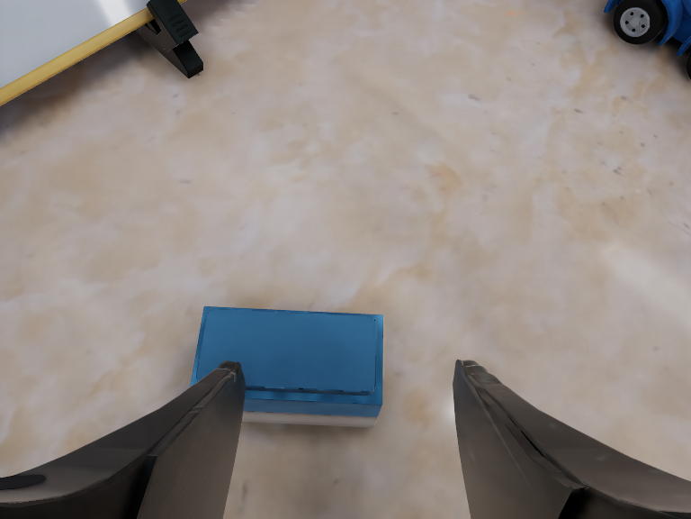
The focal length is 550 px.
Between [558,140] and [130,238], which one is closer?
[130,238]

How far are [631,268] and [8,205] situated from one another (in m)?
0.289

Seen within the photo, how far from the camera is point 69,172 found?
266 mm

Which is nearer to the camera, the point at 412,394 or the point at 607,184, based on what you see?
the point at 412,394

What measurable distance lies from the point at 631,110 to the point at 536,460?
0.270 metres

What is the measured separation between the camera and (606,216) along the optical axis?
263 mm

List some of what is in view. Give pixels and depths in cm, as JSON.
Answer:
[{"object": "black holder", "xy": [166, 13], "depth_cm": 27.0}]

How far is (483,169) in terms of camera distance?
0.274 meters

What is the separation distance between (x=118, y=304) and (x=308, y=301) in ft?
0.266

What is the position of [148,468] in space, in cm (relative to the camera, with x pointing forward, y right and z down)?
(8.5, -3.0, 3.2)

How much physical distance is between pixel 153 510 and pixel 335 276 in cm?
16.4

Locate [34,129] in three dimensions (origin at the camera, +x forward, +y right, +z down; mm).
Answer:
(278, -157, -66)

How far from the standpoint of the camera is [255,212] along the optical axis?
25.9 centimetres

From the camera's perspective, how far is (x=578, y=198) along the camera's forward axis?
26.7 centimetres

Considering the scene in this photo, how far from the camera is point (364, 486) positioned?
0.670 ft

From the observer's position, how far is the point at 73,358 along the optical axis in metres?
0.224

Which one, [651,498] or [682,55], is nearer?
[651,498]

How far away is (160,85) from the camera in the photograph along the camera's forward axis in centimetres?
29.4
